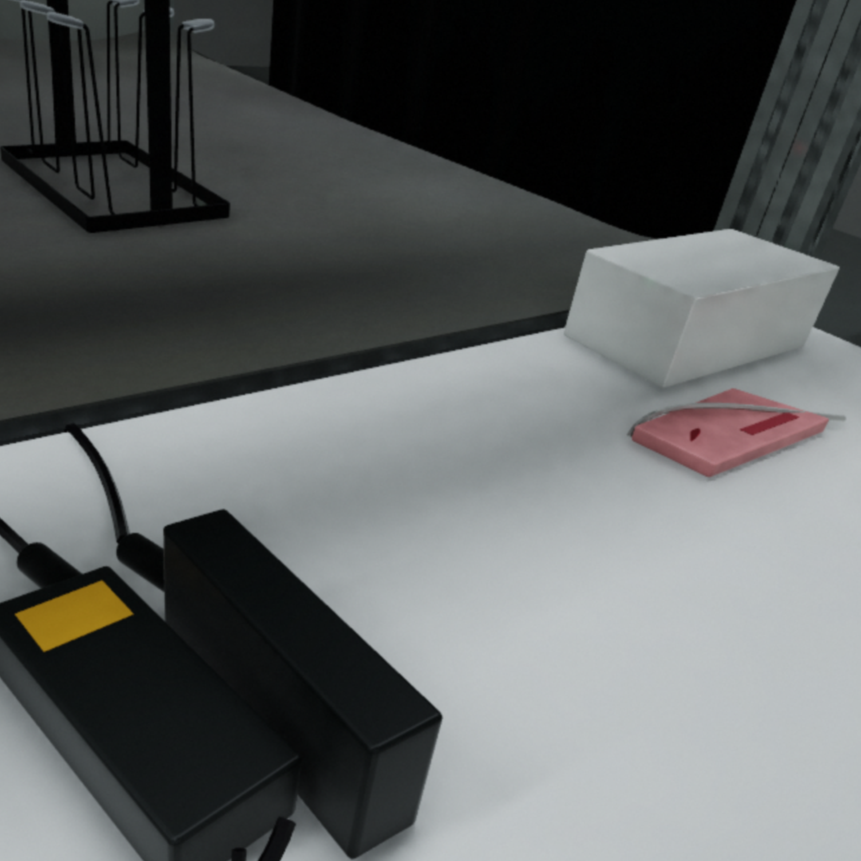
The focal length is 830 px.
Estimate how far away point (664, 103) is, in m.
0.820
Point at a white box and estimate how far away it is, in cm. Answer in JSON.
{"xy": [631, 315], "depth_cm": 55.6}
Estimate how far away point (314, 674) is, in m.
0.243
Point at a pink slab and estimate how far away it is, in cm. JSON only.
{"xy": [705, 433], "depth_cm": 48.4}
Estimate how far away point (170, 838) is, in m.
0.222
